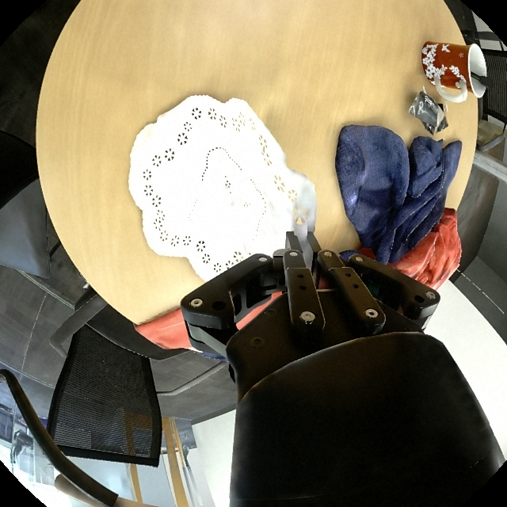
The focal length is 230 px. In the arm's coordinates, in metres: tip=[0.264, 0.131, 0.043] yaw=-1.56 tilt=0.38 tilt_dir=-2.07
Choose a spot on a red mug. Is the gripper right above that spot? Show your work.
Red mug: at (438, 78)
Spot straight below the gripper: (251, 188)
Gap right in the image ≈ 0.308 m
Gap up in the image ≈ 0.201 m
Image right, in the arm's axes = (cos(yaw), sin(yaw)) = (cos(-1.56), sin(-1.56)) = (0.011, -1.000)
Image up, in the arm's axes = (-sin(yaw), cos(yaw)) = (1.000, 0.011)
Move = gap right * image right + gap up * image up = 0.308 * (0.011, -1.000) + 0.201 * (1.000, 0.011) = (0.204, -0.306) m
New position = tip + move = (0.264, 0.131) + (0.204, -0.306) = (0.468, -0.175) m
Distance to move = sqrt(0.204^2 + (-0.306)^2) = 0.368 m
Lined up (within 0.02 m)? 0.368 >= 0.02, so no
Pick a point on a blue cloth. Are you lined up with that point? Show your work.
Blue cloth: at (428, 172)
Spot straight below the gripper: (251, 188)
Gap right in the image ≈ 0.303 m
Gap up in the image ≈ 0.030 m
Image right, in the arm's axes = (cos(yaw), sin(yaw)) = (cos(-1.56), sin(-1.56)) = (0.011, -1.000)
Image up, in the arm's axes = (-sin(yaw), cos(yaw)) = (1.000, 0.011)
Move = gap right * image right + gap up * image up = 0.303 * (0.011, -1.000) + 0.030 * (1.000, 0.011) = (0.033, -0.303) m
New position = tip + move = (0.264, 0.131) + (0.033, -0.303) = (0.297, -0.172) m
Distance to move = sqrt(0.033^2 + (-0.303)^2) = 0.305 m
Lined up (within 0.02 m)? 0.305 >= 0.02, so no
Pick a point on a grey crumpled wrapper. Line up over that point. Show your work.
Grey crumpled wrapper: at (418, 108)
Spot straight below the gripper: (251, 188)
Gap right in the image ≈ 0.250 m
Gap up in the image ≈ 0.130 m
Image right, in the arm's axes = (cos(yaw), sin(yaw)) = (cos(-1.56), sin(-1.56)) = (0.011, -1.000)
Image up, in the arm's axes = (-sin(yaw), cos(yaw)) = (1.000, 0.011)
Move = gap right * image right + gap up * image up = 0.250 * (0.011, -1.000) + 0.130 * (1.000, 0.011) = (0.133, -0.249) m
New position = tip + move = (0.264, 0.131) + (0.133, -0.249) = (0.397, -0.118) m
Distance to move = sqrt(0.133^2 + (-0.249)^2) = 0.282 m
Lined up to begin with (within 0.02 m)? 0.282 >= 0.02, so no
